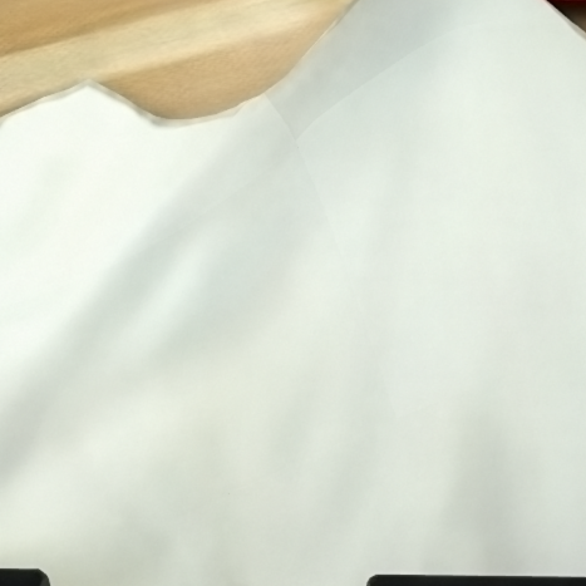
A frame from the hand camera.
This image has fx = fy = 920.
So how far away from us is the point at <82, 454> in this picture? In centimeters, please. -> 19.5
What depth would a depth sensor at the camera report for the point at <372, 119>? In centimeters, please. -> 19.9
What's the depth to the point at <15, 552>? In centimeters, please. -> 18.6
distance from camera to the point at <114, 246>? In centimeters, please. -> 23.5
